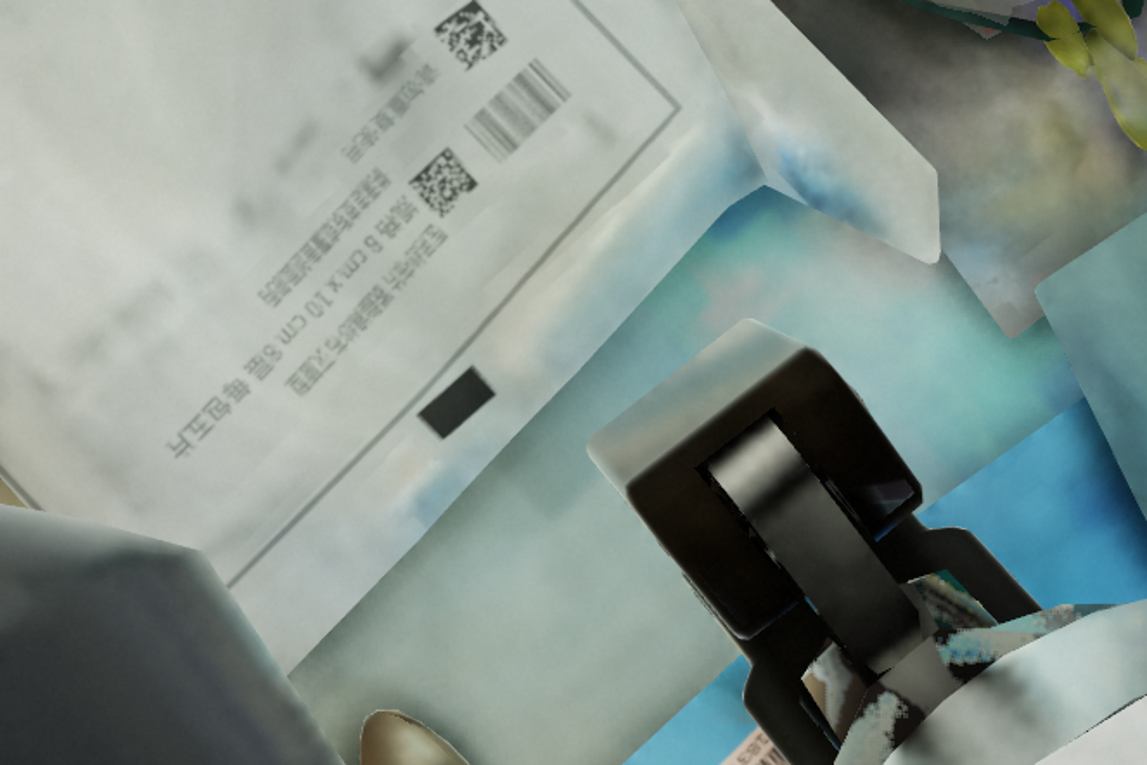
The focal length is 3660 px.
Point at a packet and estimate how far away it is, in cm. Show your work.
Position in the image: (820, 149)
Opposite edges: (747, 139), (828, 60)
Apparent size = √((828 − 747)² + (139 − 60)²) = 113 px
Real size ≈ 1.6 cm
Depth = focal length × real size / apparent size = 3660 × 1.6 / 113 = 51.8 cm
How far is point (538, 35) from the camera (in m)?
0.511
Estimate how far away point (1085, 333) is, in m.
0.499
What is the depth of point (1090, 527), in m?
0.505
